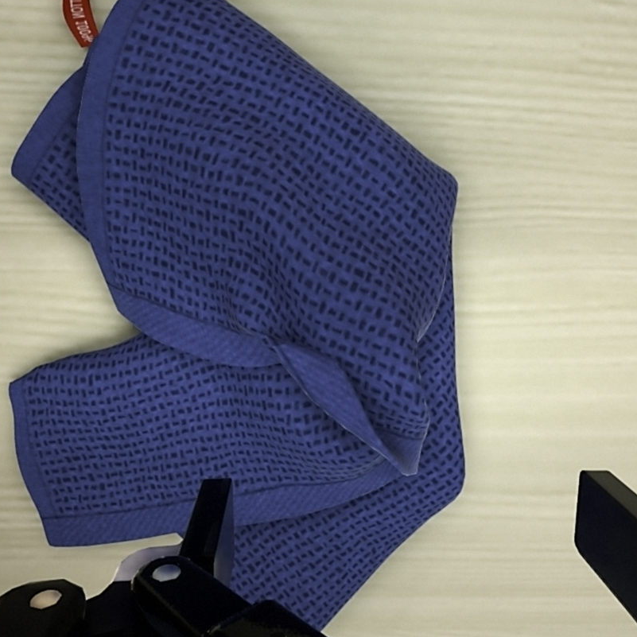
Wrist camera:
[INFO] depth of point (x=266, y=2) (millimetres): 241
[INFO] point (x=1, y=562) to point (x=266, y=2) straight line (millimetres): 265
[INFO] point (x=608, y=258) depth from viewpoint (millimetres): 265
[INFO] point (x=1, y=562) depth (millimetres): 279
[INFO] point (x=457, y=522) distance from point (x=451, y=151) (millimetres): 165
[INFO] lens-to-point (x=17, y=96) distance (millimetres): 243
